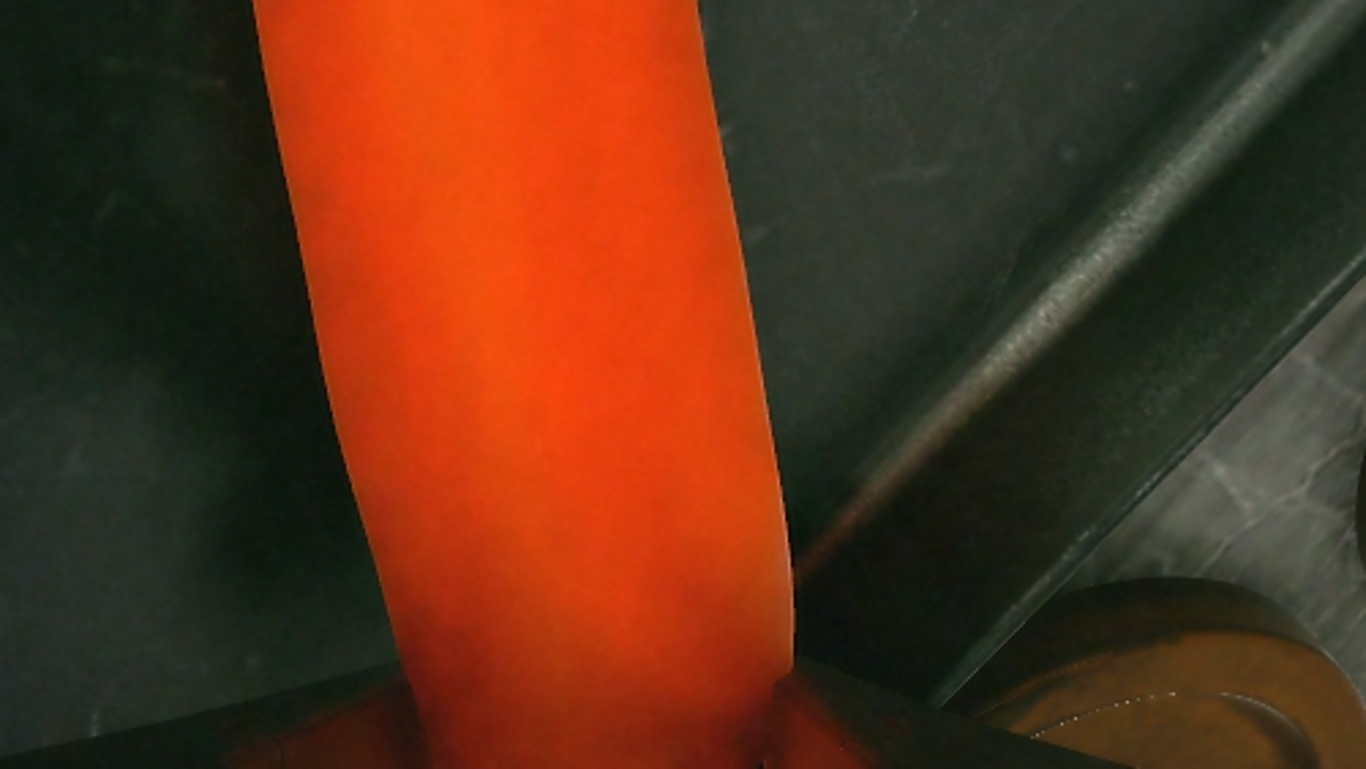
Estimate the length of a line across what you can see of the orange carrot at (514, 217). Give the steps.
Physical size ~ 3.4 cm
Endpoints: (302, 256), (727, 180)
Size in the image = sqrt((727 - 302)**2 + (256 - 180)**2) = 432 px
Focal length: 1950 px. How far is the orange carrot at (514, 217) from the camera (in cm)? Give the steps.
Distance = focal length * physical size / size in the image = 1950 * 3.4 / 432 = 15.3 cm
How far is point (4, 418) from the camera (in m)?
0.18
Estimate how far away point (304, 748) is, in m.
0.15
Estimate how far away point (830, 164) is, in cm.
20.7
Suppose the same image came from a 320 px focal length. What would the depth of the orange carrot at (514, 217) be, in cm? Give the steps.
Distance = focal length * physical size / size in the image = 320 * 3.4 / 432 = 2.5 cm
